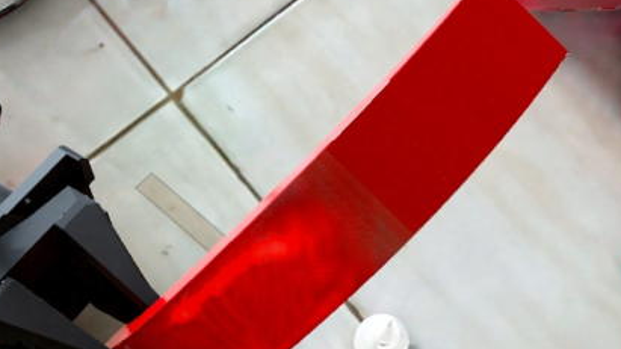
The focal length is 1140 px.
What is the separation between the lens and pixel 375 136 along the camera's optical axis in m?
0.387

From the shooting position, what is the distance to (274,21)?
78.4 cm

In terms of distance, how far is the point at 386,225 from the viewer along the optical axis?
389 mm

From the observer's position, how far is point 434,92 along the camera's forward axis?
39.3cm

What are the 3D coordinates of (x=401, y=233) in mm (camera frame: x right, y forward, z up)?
(31, 390, -20)

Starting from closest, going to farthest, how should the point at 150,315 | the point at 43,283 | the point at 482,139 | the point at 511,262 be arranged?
the point at 482,139, the point at 150,315, the point at 43,283, the point at 511,262

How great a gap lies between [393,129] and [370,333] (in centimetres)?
31.4

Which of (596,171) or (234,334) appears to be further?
(596,171)

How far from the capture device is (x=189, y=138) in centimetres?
76.2

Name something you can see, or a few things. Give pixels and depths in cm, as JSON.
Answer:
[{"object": "curved red letter shell", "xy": [224, 307], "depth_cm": 40.9}]

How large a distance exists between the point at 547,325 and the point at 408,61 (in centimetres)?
37.9

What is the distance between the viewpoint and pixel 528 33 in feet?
1.365

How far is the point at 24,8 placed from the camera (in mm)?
788

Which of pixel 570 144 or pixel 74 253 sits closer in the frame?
pixel 74 253

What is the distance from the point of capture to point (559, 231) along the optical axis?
2.438 feet

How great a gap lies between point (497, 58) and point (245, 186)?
1.205 feet

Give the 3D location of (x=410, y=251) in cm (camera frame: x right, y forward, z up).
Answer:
(6.5, 74.0, -5.0)

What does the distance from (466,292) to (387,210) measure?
1.173 ft
